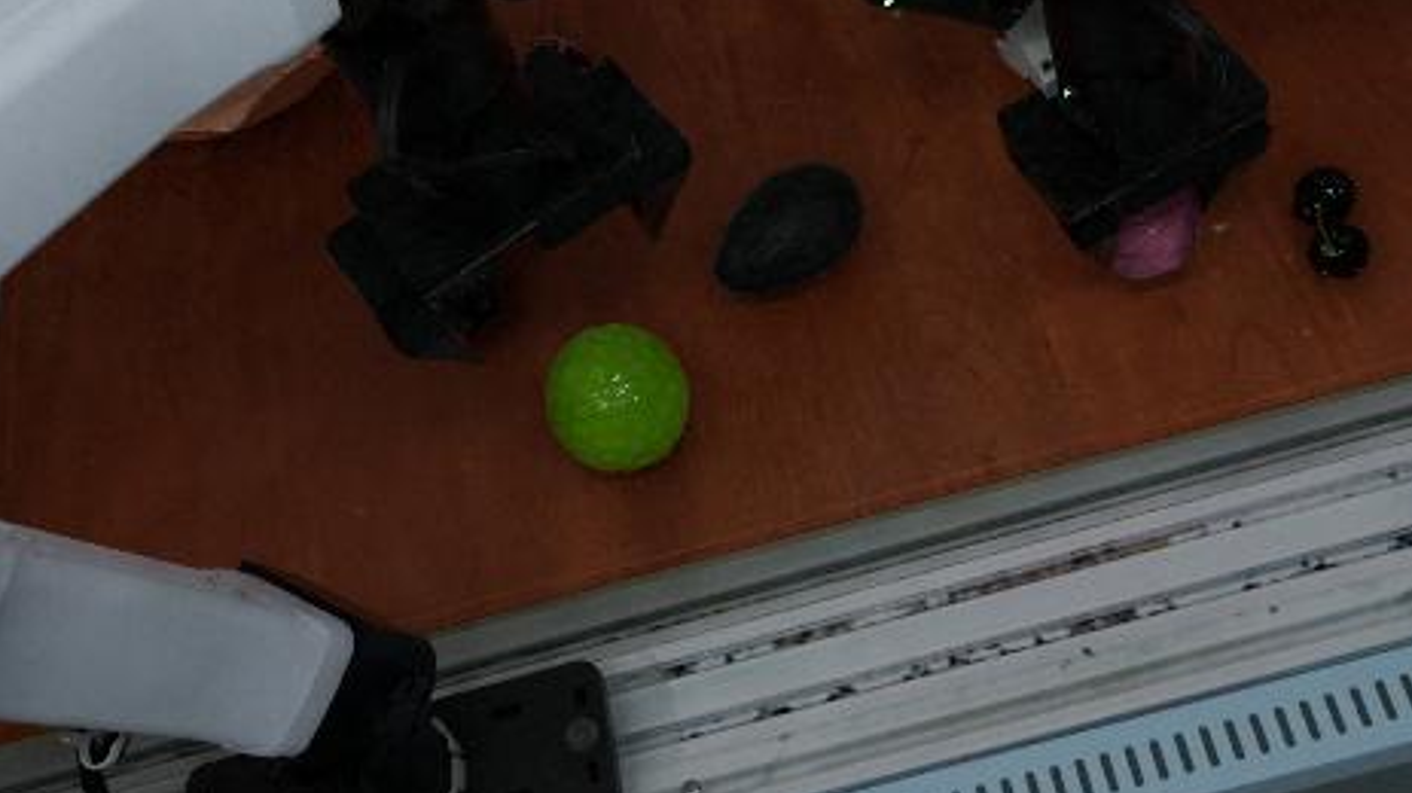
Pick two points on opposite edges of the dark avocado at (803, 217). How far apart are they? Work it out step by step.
Physical span ≈ 8.7 cm
Opposite edges: (728, 292), (847, 174)
Span in pixels = √((847 - 728)² + (292 - 174)²) = 168 px
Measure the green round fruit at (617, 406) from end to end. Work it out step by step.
Physical span ≈ 7.0 cm
Opposite edges: (617, 323), (617, 468)
Span in pixels = 468 - 323 = 145 px
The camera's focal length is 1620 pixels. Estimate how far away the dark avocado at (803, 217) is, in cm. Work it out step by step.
Distance from the camera = focal length × physical span / span in pixels = 1620 × 8.7 / 168 = 83.9 cm
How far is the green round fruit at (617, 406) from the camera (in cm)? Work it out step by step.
Distance from the camera = focal length × physical span / span in pixels = 1620 × 7.0 / 145 = 78.2 cm
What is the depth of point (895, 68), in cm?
91.6
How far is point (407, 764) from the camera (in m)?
0.647
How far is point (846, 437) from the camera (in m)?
0.806
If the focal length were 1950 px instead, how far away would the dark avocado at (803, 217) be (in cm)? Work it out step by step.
Distance from the camera = focal length × physical span / span in pixels = 1950 × 8.7 / 168 = 101.0 cm
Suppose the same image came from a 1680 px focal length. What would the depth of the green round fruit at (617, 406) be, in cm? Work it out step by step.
Distance from the camera = focal length × physical span / span in pixels = 1680 × 7.0 / 145 = 81.1 cm
